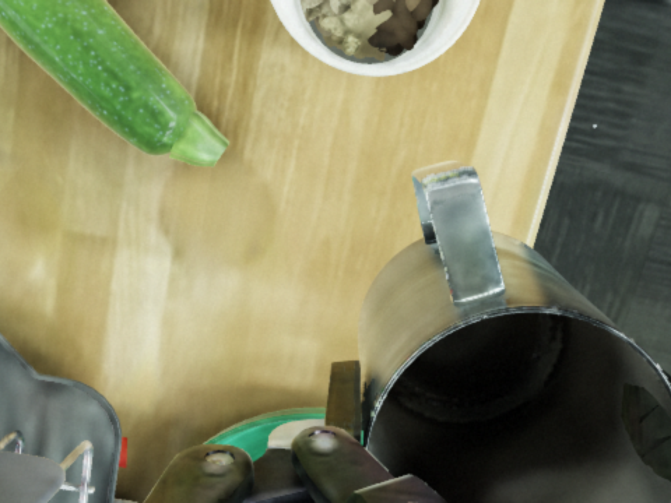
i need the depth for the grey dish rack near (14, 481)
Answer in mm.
About 236 mm
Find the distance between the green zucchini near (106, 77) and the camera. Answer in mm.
About 261 mm
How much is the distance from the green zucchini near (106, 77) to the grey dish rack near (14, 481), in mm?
About 159 mm
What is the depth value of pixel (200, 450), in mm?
About 114 mm
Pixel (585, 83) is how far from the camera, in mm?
About 1017 mm
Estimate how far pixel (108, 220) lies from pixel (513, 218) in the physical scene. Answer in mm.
About 200 mm
